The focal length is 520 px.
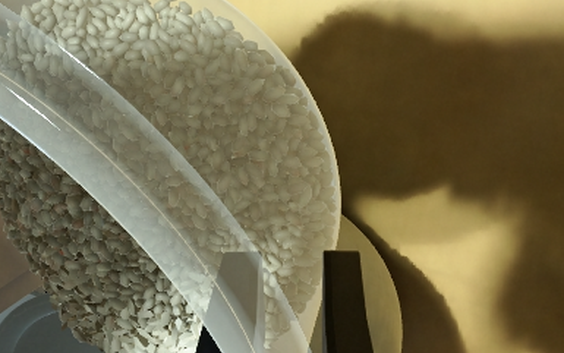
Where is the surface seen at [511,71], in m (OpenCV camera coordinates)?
(0.128, -0.059, 0.277)

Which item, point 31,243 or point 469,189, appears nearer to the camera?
point 31,243

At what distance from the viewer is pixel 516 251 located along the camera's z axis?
1.082 ft

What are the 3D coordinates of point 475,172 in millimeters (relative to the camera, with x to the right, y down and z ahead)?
(120, -3, 313)

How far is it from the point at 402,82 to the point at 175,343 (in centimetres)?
21.0

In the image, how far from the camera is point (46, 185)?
0.148m

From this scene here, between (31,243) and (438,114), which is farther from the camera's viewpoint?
(438,114)

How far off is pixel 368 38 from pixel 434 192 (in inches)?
4.24

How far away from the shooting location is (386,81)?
304mm

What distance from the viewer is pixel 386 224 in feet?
1.157

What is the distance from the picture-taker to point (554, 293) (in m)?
0.335

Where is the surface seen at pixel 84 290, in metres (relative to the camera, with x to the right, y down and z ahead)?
(-0.057, 0.033, 0.157)

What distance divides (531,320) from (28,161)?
33.1cm

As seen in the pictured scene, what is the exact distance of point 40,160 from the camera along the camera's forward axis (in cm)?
14.6

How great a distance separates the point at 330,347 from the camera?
0.078 meters

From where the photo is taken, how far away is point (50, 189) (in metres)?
0.147

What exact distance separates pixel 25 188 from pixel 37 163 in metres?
0.011

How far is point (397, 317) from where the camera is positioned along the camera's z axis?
339 mm

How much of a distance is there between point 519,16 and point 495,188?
105 millimetres

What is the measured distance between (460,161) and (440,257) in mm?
74
